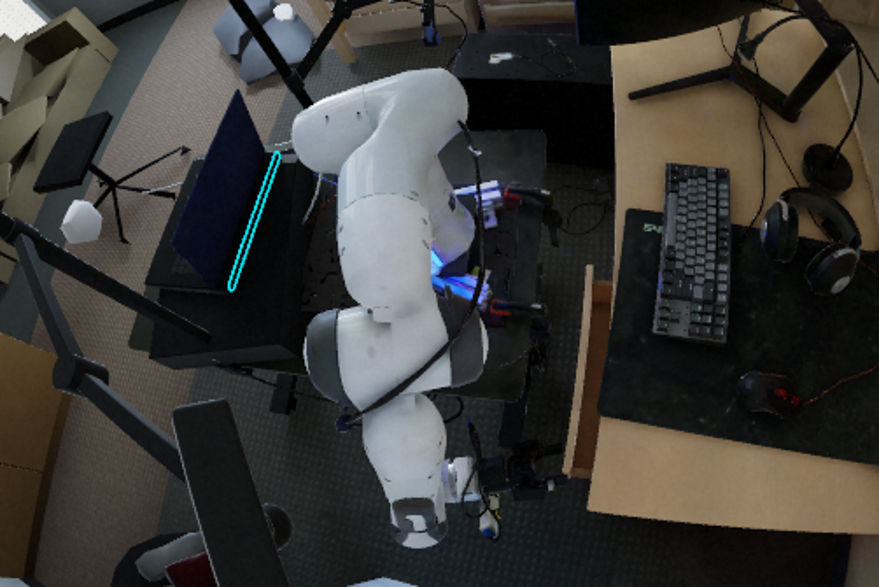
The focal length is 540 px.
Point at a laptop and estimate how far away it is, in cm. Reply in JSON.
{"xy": [196, 247], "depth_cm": 98.7}
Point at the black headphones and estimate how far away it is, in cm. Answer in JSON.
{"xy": [818, 274], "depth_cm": 67.8}
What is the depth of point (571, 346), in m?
1.63
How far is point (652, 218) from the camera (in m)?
0.90
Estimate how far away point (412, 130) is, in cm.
63.0
